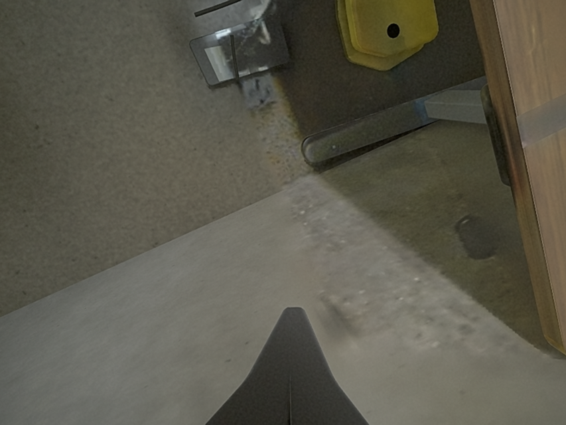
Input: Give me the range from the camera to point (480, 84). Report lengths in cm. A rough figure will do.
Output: 119
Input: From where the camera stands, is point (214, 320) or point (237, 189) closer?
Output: point (214, 320)
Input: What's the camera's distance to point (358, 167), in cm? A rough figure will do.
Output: 112
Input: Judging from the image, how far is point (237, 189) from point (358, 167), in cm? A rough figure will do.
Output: 32
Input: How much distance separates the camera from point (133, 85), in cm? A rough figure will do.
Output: 103
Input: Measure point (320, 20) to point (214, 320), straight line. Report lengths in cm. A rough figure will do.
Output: 78
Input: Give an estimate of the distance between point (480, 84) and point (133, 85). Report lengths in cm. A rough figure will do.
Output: 91
